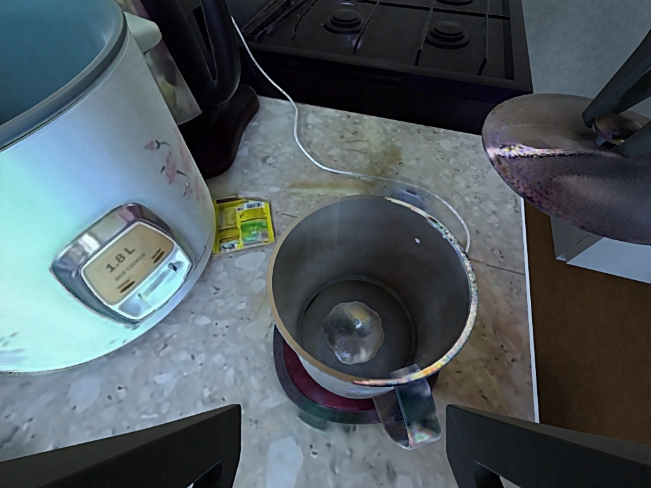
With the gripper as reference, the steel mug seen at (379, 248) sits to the right.
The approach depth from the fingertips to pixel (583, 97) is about 11 centimetres.
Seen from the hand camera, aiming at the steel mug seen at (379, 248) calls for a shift up.
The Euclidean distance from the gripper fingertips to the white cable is 34 centimetres.
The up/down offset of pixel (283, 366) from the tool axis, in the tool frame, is 5 centimetres down.
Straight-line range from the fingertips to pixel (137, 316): 21 centimetres.
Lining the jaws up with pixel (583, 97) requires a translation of 17 centimetres right and 15 centimetres up.
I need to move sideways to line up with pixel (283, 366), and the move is 4 centimetres left.
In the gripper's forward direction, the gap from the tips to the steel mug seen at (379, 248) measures 17 centimetres.
